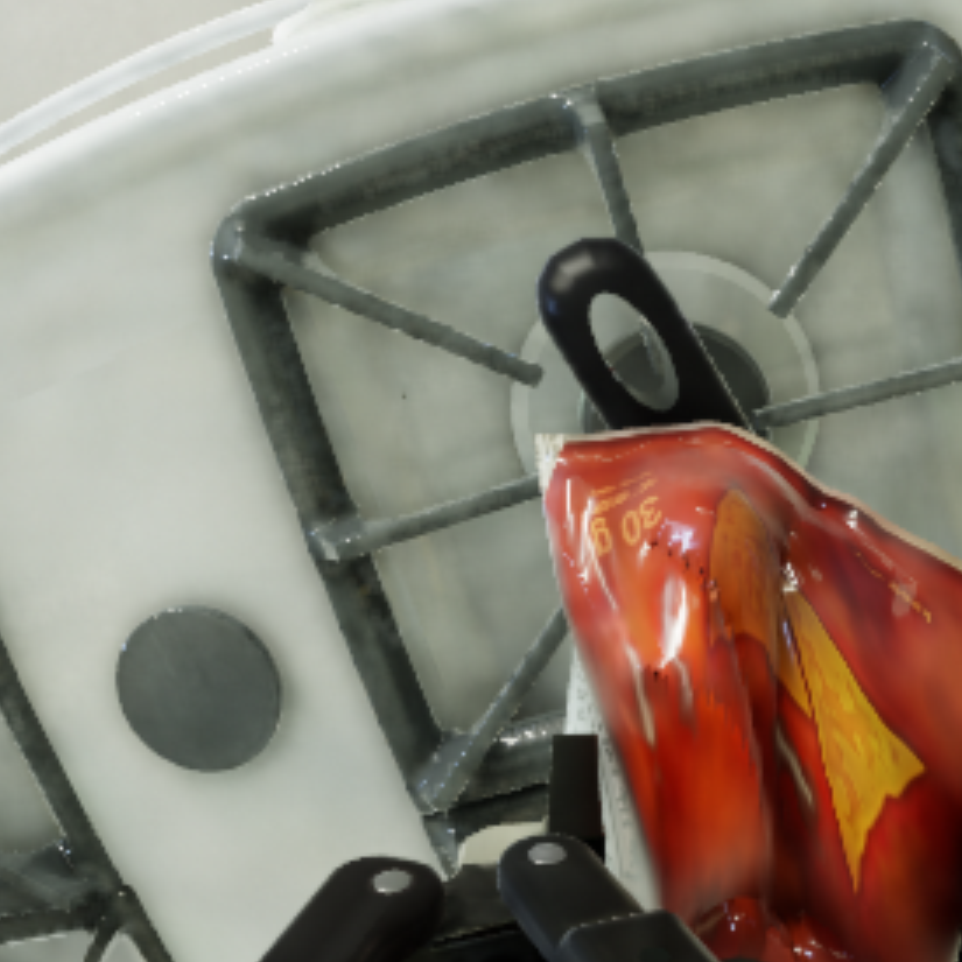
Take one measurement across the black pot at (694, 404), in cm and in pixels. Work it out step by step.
True span ≈ 2.5 cm
Opposite edges: (581, 388), (688, 320)
Span in the image = √((688 - 581)² + (388 - 320)²) = 127 px
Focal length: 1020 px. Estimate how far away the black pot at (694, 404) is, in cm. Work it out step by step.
Distance from the camera = focal length × true span / span in the image = 1020 × 2.5 / 127 = 20.1 cm
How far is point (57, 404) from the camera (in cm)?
32.7
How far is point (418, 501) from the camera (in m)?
0.372
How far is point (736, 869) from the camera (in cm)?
13.9
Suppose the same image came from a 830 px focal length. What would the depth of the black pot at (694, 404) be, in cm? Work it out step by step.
Distance from the camera = focal length × true span / span in the image = 830 × 2.5 / 127 = 16.3 cm
